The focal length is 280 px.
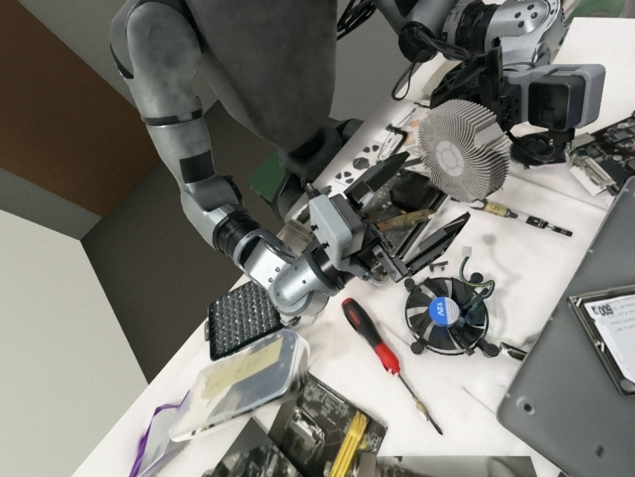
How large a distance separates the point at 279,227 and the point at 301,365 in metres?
1.180

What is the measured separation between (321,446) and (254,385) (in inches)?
4.64

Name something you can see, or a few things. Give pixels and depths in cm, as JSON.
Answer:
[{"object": "gray laptop bottom cover", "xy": [556, 412], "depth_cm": 26.5}, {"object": "silver round finned heatsink", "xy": [466, 160], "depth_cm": 22.1}, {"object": "silver laptop hard drive", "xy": [618, 346], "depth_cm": 26.3}, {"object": "red handled screwdriver", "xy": [362, 319], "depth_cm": 38.1}, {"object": "clear plastic container", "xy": [206, 402], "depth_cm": 37.2}, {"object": "black cpu cooler fan", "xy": [458, 329], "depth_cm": 32.2}]

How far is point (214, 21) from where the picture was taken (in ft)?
0.936

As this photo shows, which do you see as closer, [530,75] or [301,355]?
[530,75]

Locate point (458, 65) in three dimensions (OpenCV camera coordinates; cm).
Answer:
(13.2, -16.0, 25.3)

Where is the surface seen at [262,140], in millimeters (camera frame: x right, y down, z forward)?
(-378, -675, 1912)

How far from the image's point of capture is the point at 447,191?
0.268m

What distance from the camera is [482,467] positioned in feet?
0.957

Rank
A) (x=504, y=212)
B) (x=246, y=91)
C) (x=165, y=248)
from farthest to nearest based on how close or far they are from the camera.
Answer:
(x=165, y=248)
(x=504, y=212)
(x=246, y=91)

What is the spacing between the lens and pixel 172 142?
32.3cm

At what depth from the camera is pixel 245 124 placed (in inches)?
18.15

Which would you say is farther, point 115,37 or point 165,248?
point 165,248

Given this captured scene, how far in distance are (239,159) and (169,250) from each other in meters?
0.745

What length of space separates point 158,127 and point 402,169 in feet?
1.210

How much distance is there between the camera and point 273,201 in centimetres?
65.8

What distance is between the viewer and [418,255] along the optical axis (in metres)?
0.246

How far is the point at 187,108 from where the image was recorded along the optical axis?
31.4cm
